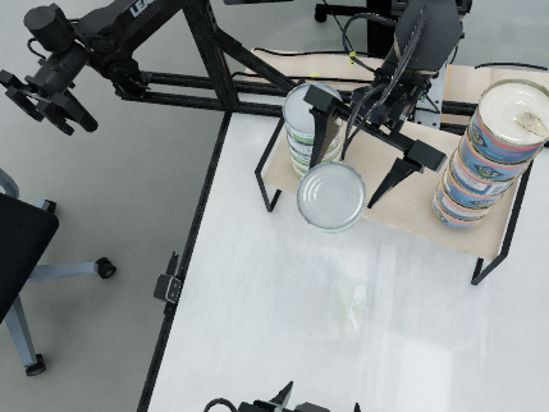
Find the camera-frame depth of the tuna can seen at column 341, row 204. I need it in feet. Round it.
2 ft
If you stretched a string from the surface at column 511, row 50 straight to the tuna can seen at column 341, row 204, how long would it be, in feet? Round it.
6 ft
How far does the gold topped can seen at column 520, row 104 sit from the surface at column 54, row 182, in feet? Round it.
6 ft
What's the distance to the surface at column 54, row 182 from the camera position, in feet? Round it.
6 ft
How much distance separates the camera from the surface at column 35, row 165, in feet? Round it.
7 ft
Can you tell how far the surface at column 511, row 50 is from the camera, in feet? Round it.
6 ft
